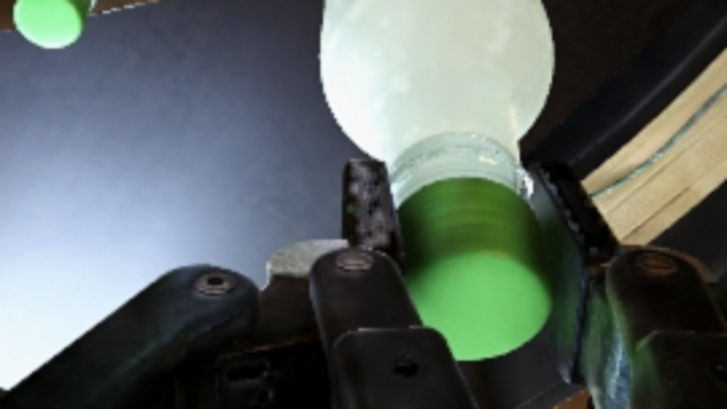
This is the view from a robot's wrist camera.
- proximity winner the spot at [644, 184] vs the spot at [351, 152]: the spot at [351, 152]
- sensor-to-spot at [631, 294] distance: 12.3 cm
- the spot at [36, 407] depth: 9.7 cm
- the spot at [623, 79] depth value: 63.3 cm
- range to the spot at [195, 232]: 64.6 cm
